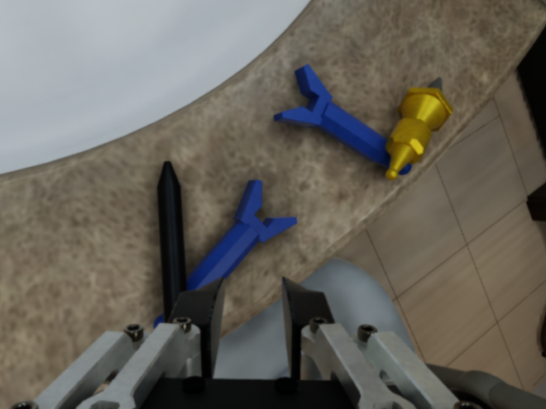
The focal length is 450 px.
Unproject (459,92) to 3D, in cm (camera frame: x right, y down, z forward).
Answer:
(13.3, -8.0, 32.9)

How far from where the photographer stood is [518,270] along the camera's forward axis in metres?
1.522

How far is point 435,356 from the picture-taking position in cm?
138.8

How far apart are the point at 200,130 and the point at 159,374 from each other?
0.172 metres

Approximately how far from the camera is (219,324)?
165mm

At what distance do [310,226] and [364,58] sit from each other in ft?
0.375

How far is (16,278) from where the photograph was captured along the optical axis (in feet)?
0.711

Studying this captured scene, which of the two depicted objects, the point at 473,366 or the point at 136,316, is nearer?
the point at 136,316

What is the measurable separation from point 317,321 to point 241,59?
0.205m

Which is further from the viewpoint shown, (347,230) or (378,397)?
(347,230)

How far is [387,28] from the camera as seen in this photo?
0.301 metres

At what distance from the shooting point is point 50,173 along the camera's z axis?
22.2 centimetres

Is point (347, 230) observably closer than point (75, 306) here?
No

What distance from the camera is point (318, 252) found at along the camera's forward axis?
28.6 cm

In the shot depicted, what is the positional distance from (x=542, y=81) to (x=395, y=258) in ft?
2.352

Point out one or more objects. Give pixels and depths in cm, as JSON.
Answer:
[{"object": "black pointed rod", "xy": [169, 219], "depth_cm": 23.0}, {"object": "pinnacle", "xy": [416, 103], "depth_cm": 28.5}, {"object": "strut", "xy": [241, 245], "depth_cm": 24.7}]

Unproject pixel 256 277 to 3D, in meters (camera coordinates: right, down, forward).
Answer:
(-0.010, 0.043, 0.269)

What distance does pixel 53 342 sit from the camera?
0.224m
